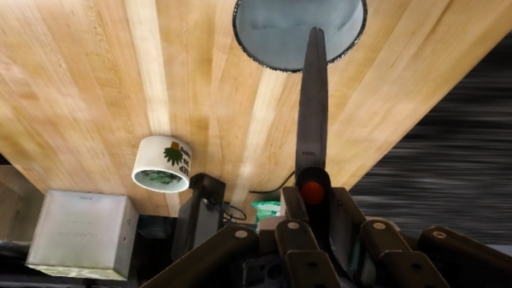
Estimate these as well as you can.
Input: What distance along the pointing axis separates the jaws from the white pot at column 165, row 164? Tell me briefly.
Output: 306 mm ahead.
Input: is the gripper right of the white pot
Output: Yes.
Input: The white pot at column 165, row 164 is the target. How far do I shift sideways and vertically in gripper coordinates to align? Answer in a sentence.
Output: It's 138 mm left and 86 mm down.
